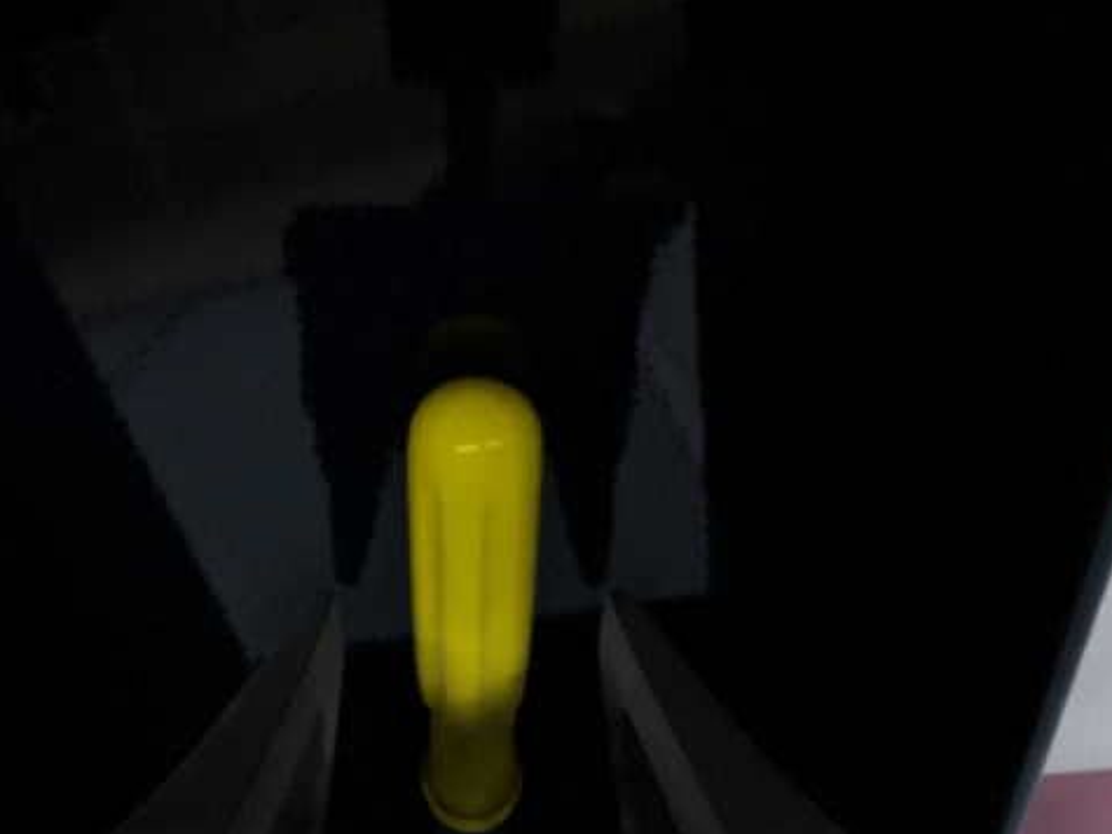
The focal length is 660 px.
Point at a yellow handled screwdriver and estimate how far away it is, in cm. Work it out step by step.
Location: (457, 626)
Endpoints: (412, 607), (533, 607)
Span in pixels = 533 - 412 = 121 px
Actual span ≈ 1.7 cm
Depth = focal length · actual span / span in pixels = 660 · 1.7 / 121 = 9.3 cm
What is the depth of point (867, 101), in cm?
6.1
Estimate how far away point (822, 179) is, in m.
0.072
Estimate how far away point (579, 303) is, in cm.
8.4
